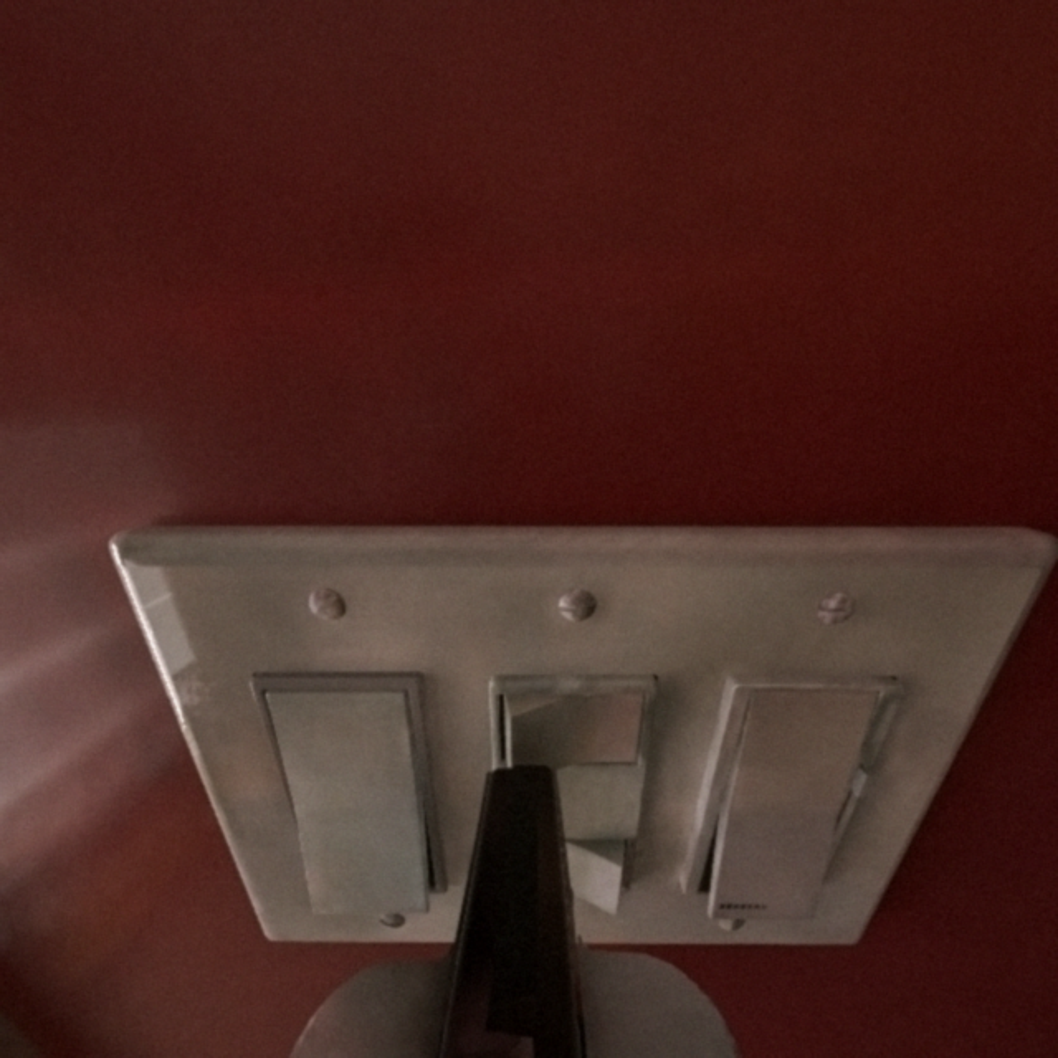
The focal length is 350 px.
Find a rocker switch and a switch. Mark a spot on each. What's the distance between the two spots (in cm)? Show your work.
Rocker switch: pixel (797, 800), depth ≈ 7.3 cm
Switch: pixel (548, 736), depth ≈ 6.8 cm
Difference across the image ≈ 5.6 cm
Depth difference = 7.3 − 6.8 = 0.5 cm
Total distance = √(difference across the image² + depth difference²) = √(5.6² + 0.5²) = 5.6 cm
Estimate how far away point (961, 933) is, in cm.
10.5
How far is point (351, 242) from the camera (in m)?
0.05
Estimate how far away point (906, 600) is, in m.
0.06
